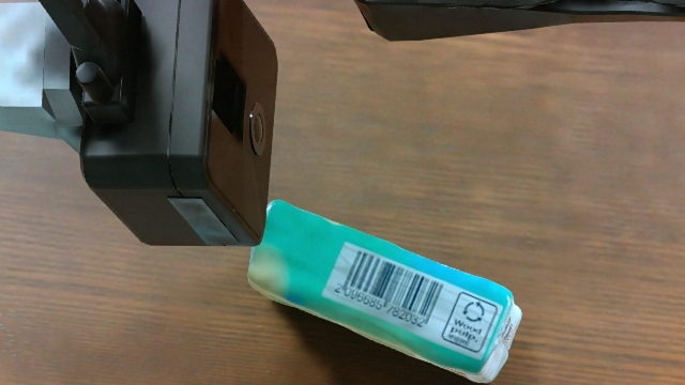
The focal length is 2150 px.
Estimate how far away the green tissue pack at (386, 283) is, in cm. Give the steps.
Actual size ~ 2.7 cm
Opposite edges: (365, 336), (400, 248)
Size in pixels = sqrt((400 - 365)**2 + (336 - 248)**2) = 95 px
Distance = focal length * actual size / size in pixels = 2150 * 2.7 / 95 = 61.1 cm
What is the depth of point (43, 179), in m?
0.65
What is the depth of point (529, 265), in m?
0.64
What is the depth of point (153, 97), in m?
0.38
